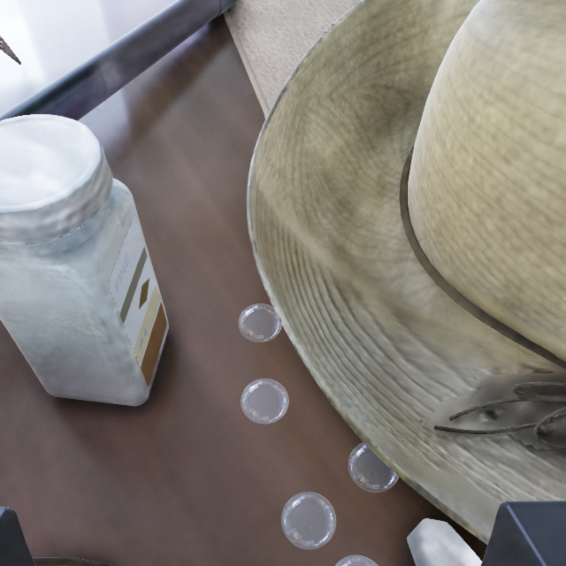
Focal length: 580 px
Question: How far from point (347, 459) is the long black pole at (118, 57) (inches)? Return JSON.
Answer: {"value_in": 10.3}

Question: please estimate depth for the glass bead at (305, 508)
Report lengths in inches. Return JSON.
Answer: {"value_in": 7.8}

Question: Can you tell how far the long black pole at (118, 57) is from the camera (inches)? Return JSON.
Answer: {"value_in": 13.3}

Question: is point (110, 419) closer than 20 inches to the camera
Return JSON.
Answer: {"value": true}

